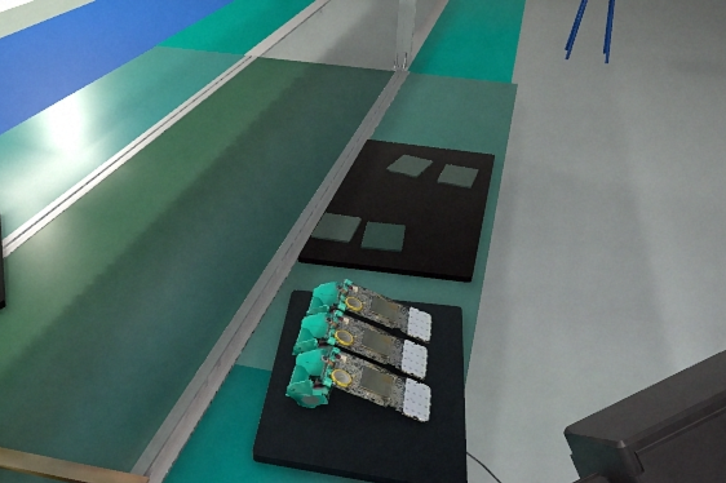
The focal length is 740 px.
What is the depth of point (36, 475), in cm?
80.9
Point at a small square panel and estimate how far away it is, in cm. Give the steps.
Position in the image: (377, 238)
Edges: (364, 234), (402, 238)
Span in the image = √((402 − 364)² + (238 − 234)²) = 38 px
Physical span ≈ 6.6 cm
Depth = focal length × physical span ÷ span in the image = 740 × 6.6 ÷ 38 = 128.5 cm
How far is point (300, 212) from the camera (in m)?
1.361
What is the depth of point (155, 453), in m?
0.839
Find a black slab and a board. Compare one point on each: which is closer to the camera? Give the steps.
Black slab: at (433, 231), depth ≈ 129.1 cm
Board: at (376, 348), depth ≈ 95.6 cm
Compare the depths: 95.6 < 129.1
Answer: board
